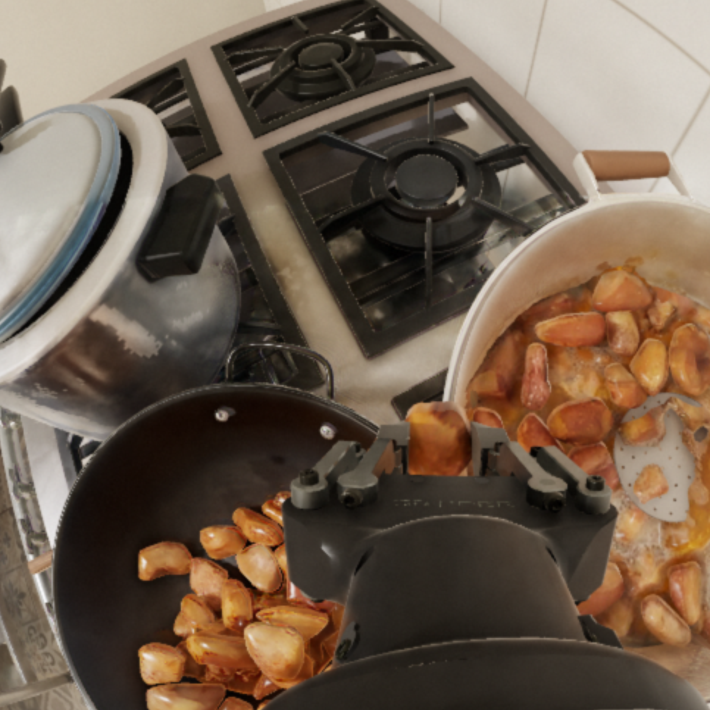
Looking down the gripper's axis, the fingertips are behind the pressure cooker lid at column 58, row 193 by 0.5 centimetres.
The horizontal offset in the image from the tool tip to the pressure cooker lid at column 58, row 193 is 23.9 centimetres left.
